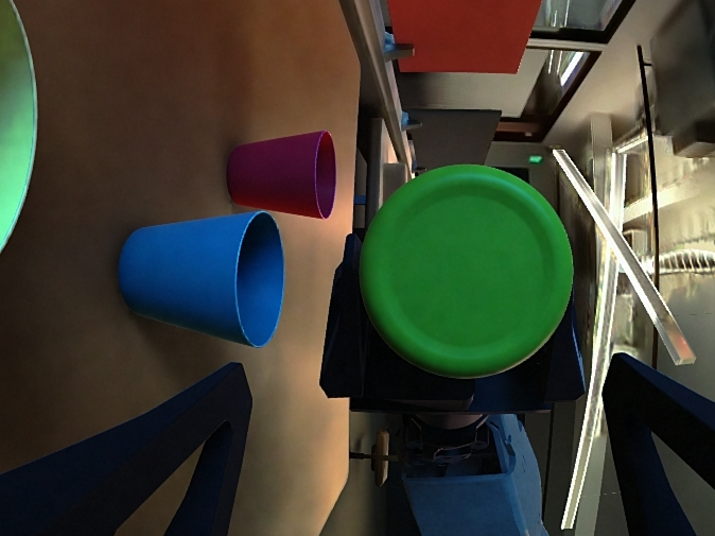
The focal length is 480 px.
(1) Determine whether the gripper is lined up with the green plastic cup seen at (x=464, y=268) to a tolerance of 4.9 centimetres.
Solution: yes
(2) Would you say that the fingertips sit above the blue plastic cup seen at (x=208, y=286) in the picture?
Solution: no
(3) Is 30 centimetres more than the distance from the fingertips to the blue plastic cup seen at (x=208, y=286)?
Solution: yes
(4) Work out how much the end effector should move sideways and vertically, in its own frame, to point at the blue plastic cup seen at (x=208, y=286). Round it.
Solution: left 11 centimetres, then down 4 centimetres
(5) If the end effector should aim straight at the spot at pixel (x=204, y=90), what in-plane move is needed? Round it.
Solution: left 17 centimetres, then up 3 centimetres
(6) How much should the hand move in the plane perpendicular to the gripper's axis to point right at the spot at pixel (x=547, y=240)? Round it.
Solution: right 3 centimetres, then up 3 centimetres
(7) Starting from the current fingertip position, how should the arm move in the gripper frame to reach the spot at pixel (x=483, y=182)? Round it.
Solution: right 1 centimetre, then up 4 centimetres, then forward 3 centimetres
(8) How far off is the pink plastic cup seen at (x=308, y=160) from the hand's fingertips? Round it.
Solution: 30 centimetres
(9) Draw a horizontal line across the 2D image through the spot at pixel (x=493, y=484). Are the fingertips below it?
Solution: no
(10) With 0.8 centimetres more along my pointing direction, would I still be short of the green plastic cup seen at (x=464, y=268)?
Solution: yes
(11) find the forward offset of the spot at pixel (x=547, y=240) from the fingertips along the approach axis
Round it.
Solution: 2 centimetres
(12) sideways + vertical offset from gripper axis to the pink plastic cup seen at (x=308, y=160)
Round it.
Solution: left 9 centimetres, then down 3 centimetres
